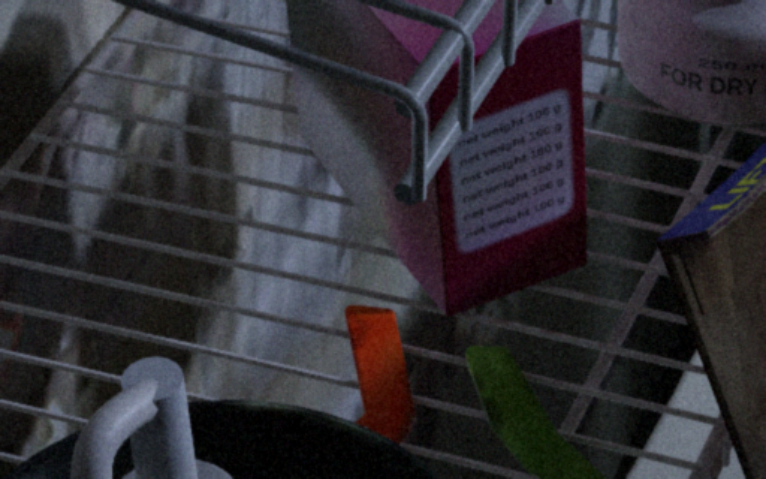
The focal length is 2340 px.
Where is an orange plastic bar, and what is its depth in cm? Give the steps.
Position in the image: (398, 415)
Opposite edges: (357, 376), (406, 371)
Span in the image = sqrt((406 - 357)**2 + (376 - 371)**2) = 49 px
True span ~ 2.0 cm
Distance from the camera = focal length * true span / span in the image = 2340 * 2.0 / 49 = 95.5 cm
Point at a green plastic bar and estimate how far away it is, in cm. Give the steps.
Position in the image: (513, 412)
Opposite edges: (501, 439), (542, 408)
Span in the image = sqrt((542 - 501)**2 + (439 - 408)**2) = 51 px
True span ~ 2.1 cm
Distance from the camera = focal length * true span / span in the image = 2340 * 2.1 / 51 = 96.4 cm
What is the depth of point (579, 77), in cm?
90.8
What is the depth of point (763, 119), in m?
1.032
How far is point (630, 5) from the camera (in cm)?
102.9
